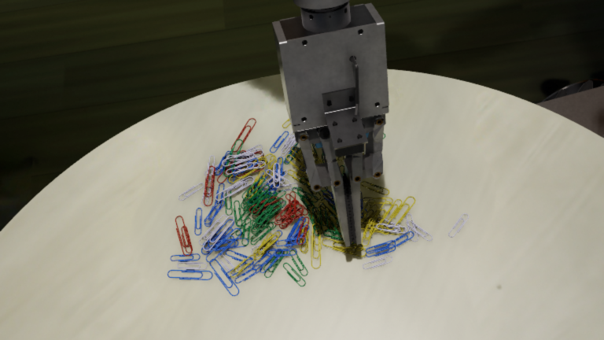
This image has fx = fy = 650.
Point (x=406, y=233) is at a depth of 67.5 cm.
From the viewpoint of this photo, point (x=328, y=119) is 52.0 cm away.
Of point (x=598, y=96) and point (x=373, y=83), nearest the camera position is point (x=373, y=83).
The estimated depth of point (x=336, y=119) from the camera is 51.9 cm.
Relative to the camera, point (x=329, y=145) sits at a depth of 55.0 cm.
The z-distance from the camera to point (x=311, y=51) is 49.1 cm.
